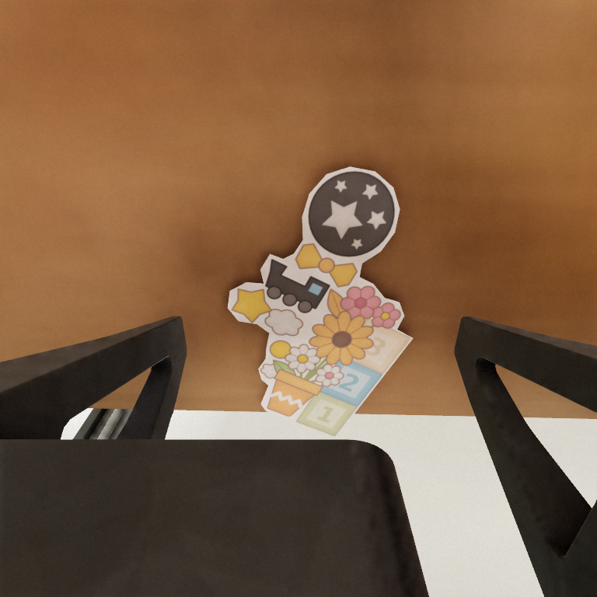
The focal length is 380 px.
Input: the depth at the point at (x=207, y=228) (mm)?
Output: 132 mm
Input: Tell which is farther away: the point at (x=246, y=413) or the point at (x=246, y=520).
Output: the point at (x=246, y=413)
Input: Find the distance between the point at (x=207, y=228) and the point at (x=548, y=432). (Unit: mm)
Output: 1703 mm
Input: What's the distance to the point at (x=548, y=432) from the camera position (mm)?
Output: 1425 mm
